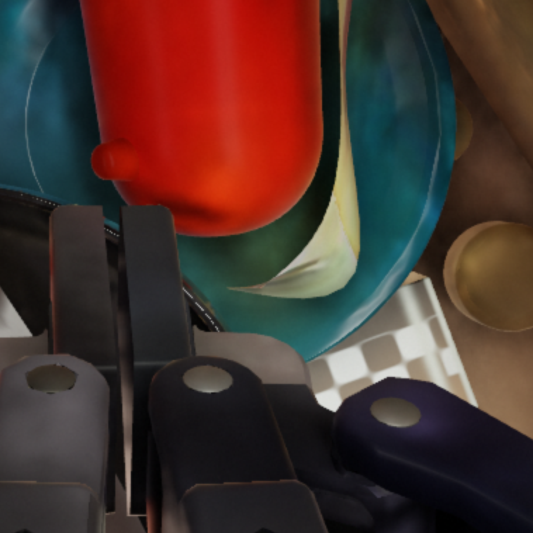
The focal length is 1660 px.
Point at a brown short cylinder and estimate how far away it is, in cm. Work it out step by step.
Pixel: (526, 279)
Edge pixels: (487, 325), (521, 223)
Apparent size = √((521 − 487)² + (325 − 223)²) = 108 px
Actual size ≈ 2.0 cm
Distance from the camera = focal length × actual size / apparent size = 1660 × 2.0 / 108 = 30.7 cm
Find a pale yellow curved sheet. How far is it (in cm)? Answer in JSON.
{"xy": [338, 262], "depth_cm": 28.6}
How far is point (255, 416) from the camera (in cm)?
16.3
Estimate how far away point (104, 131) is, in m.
0.285
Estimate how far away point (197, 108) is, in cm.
27.1
